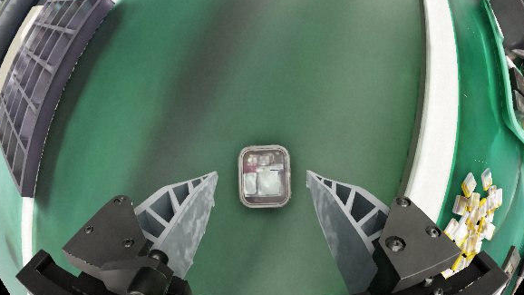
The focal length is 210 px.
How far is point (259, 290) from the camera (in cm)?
12.9
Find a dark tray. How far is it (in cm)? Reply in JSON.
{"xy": [59, 56], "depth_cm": 18.3}
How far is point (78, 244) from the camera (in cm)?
3.4
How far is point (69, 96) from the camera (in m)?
0.177
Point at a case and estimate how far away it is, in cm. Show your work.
Pixel: (257, 174)
Edge pixels: (264, 145), (264, 207)
Size in pixels = 207 - 145 = 62 px
True size ≈ 4.3 cm
Distance from the camera = focal length * true size / size in pixels = 210 * 4.3 / 62 = 14.6 cm
